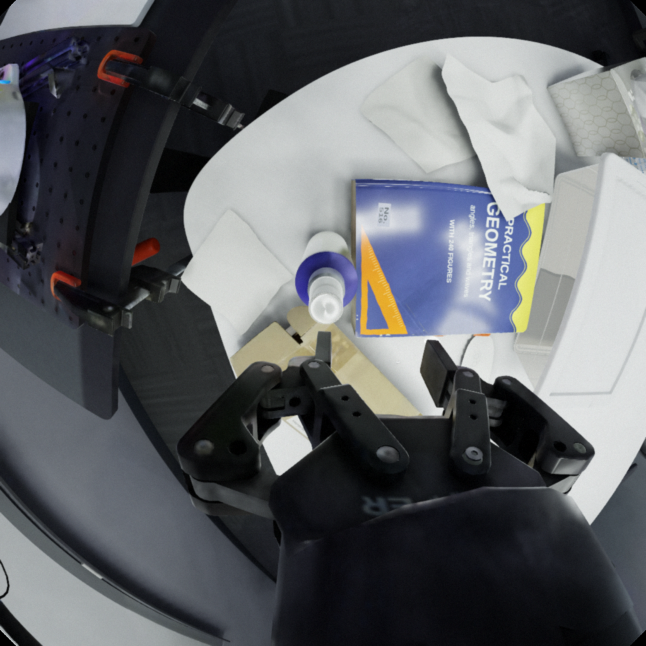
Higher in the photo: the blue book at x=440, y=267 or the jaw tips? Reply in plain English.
In the photo, the blue book at x=440, y=267 appears higher than the jaw tips.
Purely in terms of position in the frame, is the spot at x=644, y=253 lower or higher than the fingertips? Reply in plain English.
In the frame, the spot at x=644, y=253 appears higher than the fingertips.
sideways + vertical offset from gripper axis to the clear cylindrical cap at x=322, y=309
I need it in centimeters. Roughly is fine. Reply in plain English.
Move the gripper 3 cm to the left and 1 cm up.
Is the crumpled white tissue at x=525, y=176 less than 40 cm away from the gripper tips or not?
Yes
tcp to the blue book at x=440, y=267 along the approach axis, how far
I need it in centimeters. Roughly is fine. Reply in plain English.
Close to 18 cm.
